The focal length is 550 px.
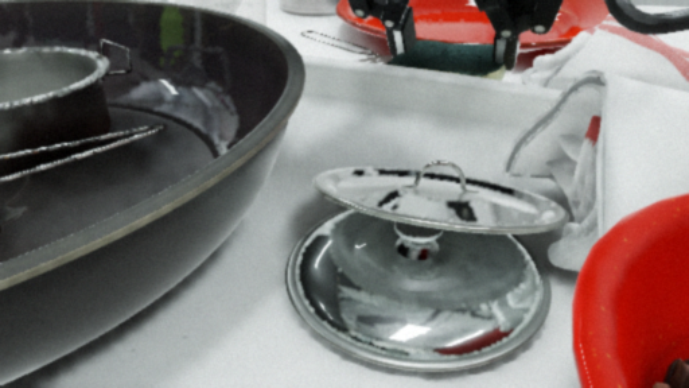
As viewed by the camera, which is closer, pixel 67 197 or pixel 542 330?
pixel 542 330

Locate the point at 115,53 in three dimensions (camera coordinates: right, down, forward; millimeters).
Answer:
(-145, -89, 346)

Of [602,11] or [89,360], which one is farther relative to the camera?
[602,11]

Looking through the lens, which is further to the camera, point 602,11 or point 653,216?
point 602,11

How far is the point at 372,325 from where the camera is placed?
168mm

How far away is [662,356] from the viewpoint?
0.140 m

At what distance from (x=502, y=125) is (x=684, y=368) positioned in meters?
0.196

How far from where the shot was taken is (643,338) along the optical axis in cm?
13.3

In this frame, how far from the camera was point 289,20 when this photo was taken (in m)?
0.565

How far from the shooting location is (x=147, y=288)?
0.510ft

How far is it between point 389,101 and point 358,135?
0.120 feet

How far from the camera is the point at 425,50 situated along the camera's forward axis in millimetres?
362

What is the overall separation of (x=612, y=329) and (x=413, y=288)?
3.11 inches

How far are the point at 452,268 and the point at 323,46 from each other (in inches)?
13.37

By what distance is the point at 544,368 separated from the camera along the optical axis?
0.538 ft

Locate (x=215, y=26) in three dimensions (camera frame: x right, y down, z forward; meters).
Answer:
(-0.073, -0.095, 0.310)

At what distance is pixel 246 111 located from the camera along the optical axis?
0.287 m
